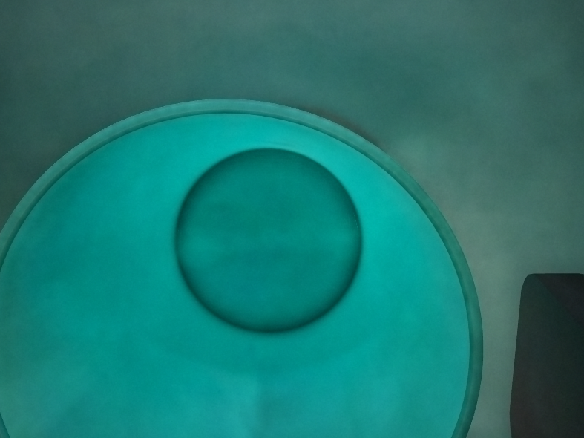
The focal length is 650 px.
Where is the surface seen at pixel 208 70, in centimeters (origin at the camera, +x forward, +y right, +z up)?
(12.2, -1.5, 2.8)

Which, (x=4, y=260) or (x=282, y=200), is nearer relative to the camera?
(x=4, y=260)

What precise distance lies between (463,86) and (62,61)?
0.229 feet

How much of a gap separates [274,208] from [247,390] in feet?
0.12

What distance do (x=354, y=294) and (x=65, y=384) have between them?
5.9 centimetres

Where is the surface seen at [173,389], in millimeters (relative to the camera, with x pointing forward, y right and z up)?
(96, -17, -25)

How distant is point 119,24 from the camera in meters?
0.11

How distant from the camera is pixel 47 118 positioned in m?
0.12

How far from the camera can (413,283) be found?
0.08 m

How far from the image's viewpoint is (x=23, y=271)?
6.6 cm

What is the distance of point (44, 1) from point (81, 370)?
0.06 metres

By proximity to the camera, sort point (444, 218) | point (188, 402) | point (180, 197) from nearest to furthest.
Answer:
1. point (444, 218)
2. point (188, 402)
3. point (180, 197)

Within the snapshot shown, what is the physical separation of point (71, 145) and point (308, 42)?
1.86 inches

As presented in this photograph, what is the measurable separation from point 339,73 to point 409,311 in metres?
0.06

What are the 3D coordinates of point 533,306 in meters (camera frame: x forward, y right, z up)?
(0.068, 0.025, -0.009)

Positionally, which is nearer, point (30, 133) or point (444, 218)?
point (444, 218)

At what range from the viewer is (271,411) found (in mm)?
97

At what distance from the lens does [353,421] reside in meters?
0.09

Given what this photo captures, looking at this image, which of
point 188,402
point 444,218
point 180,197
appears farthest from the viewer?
point 180,197

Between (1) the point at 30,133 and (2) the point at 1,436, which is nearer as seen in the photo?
(2) the point at 1,436

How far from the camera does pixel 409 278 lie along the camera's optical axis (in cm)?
8.5

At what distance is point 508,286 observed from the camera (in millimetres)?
120

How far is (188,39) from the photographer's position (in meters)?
0.12
